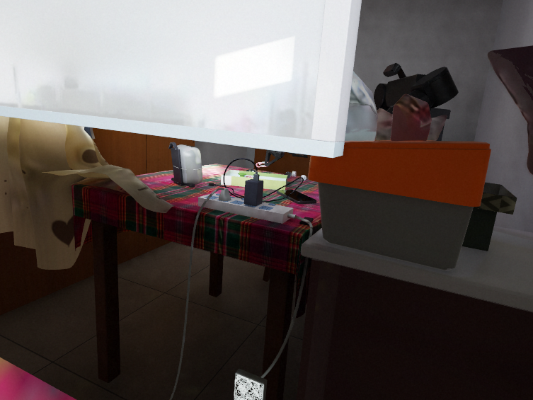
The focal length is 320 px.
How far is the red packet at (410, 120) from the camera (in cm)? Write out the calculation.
Real span: about 9.2 cm
Endpoints: (409, 140), (413, 97)
Span in the image = sqrt((413 - 409)^2 + (140 - 97)^2) = 43 px
Depth = focal length * real span / span in the image = 320 * 9.2 / 43 = 68.5 cm
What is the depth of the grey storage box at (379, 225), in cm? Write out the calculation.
Real span: about 28.0 cm
Endpoints: (320, 216), (463, 239)
Span in the image = sqrt((463 - 320)^2 + (239 - 216)^2) = 145 px
Depth = focal length * real span / span in the image = 320 * 28.0 / 145 = 61.8 cm
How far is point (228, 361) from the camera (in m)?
1.337
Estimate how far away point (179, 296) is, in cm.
177.3
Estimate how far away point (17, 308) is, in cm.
155.1
